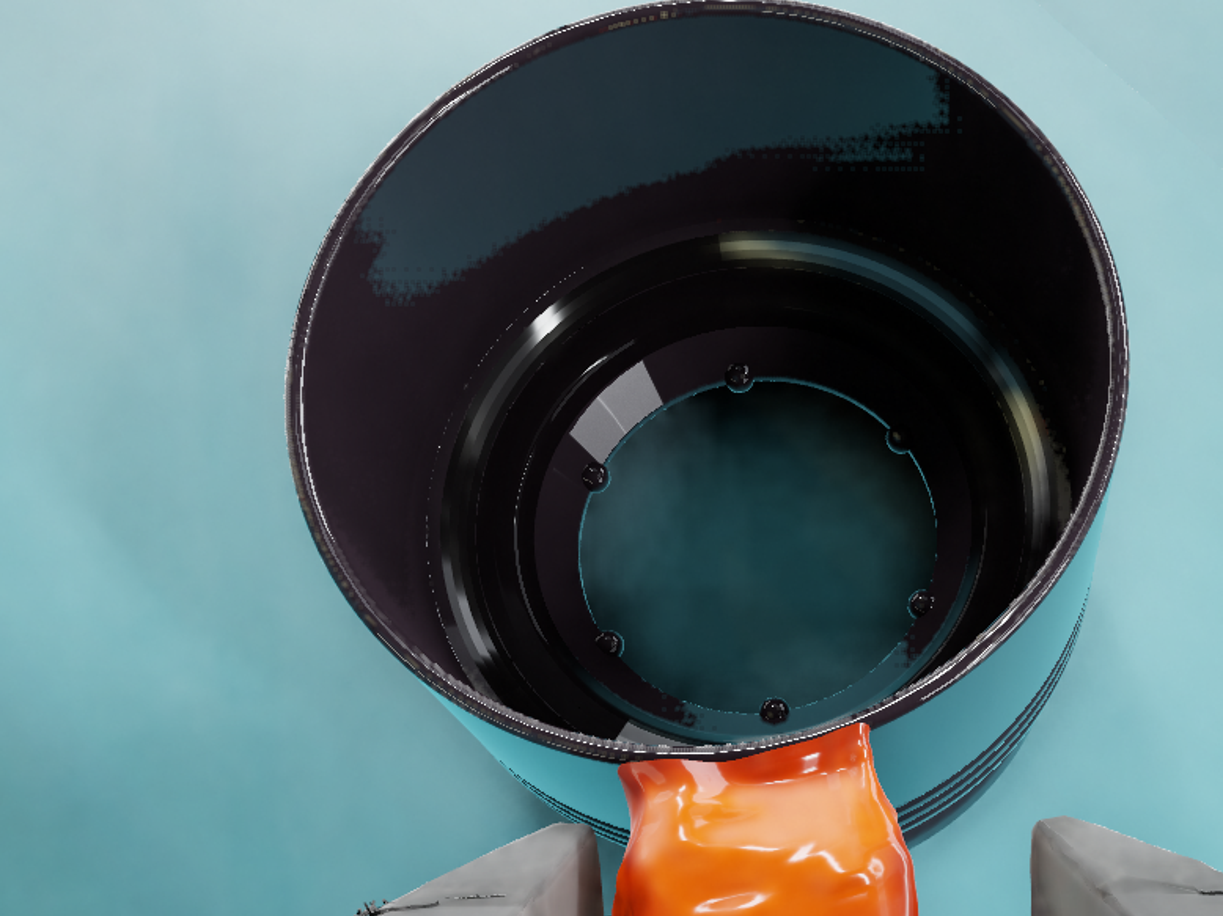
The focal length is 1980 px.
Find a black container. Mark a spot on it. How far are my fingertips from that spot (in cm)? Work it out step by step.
Where the fingertips would meet: pixel (817, 849), depth ≈ 16.7 cm
Black container: pixel (455, 355), depth ≈ 20.6 cm
Forward = object depth − fingertip depth = 20.6 − 16.7 = 3.9 cm
Right of the fingertips ≈ -3.9 cm
Down from the fingertips ≈ -4.8 cm
Distance = √(forward² + right² + down²) = √(3.9² + (-3.9)² + (-4.8)²) = 7.3 cm
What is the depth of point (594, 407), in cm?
21.5
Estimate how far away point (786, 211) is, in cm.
21.3
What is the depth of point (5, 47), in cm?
26.4
